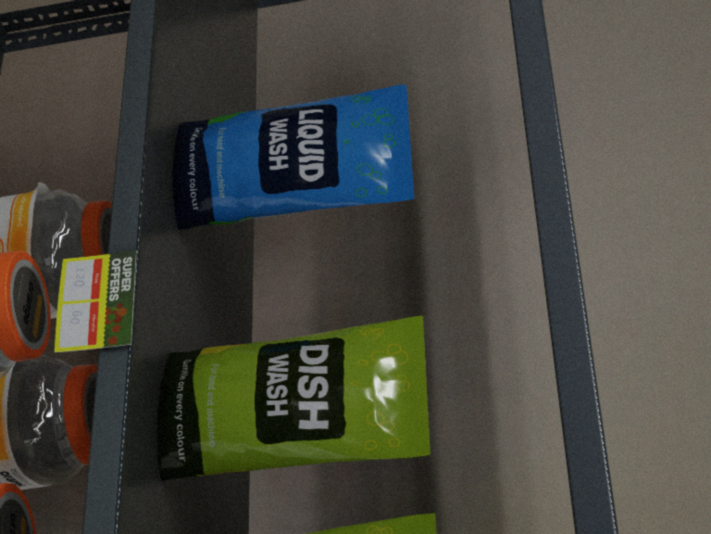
the pouch at pixel 368,168 z-depth - 4 feet
pixel 79,292 z-depth - 4 feet
pixel 3,327 z-depth - 4 feet
